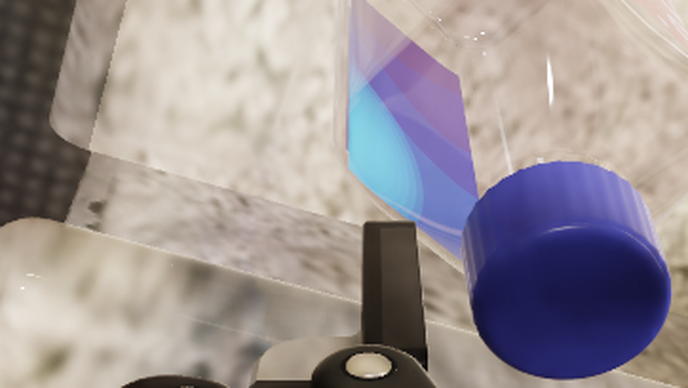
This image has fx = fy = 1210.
* **point column 519, row 379 distance to camera:** 28 cm
* **point column 607, row 274 to point column 200, row 120 straight line:** 21 cm
* **point column 481, row 267 depth estimate:** 18 cm
* **which nearer point column 607, row 274 vs point column 200, row 120:** point column 607, row 274
* **range point column 69, row 80 to point column 35, row 143:** 108 cm
